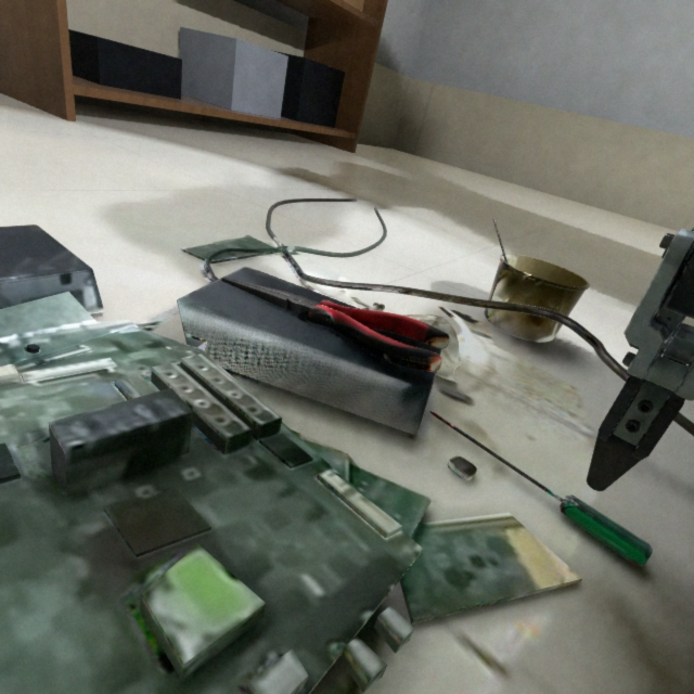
Find which of the red handled pliers at pixel (380, 345) and the green board at pixel (502, 554) lies farther from the camera.
(A) the red handled pliers (B) the green board
(A)
Which one's further back, point (487, 591) or the green screwdriver at pixel (642, 552)?
(A) the green screwdriver at pixel (642, 552) (B) point (487, 591)
(A)
How far off is point (428, 551) from whoever took this picture?
(A) 36.4 centimeters (B) 9.7 centimeters (C) 18.8 centimeters (D) 70.4 centimeters
(C)
Please report the distance between the lens and point (184, 53).
(A) 311.7 centimeters (B) 142.2 centimeters (C) 64.9 centimeters
(B)
Depth ordering question: point (66, 587) in front of point (196, 79) relative to the camera?
(A) Yes (B) No
(A)
What depth does the camera see point (247, 116) at?
(A) 401.3 centimeters (B) 280.0 centimeters (C) 136.3 centimeters (D) 195.3 centimeters
(C)
Roughly how far is the green screwdriver at pixel (642, 552) from the green board at pixel (502, 554) in the actual scene?
(A) 3.6 centimeters (B) 7.3 centimeters (C) 5.1 centimeters (D) 10.3 centimeters
(B)
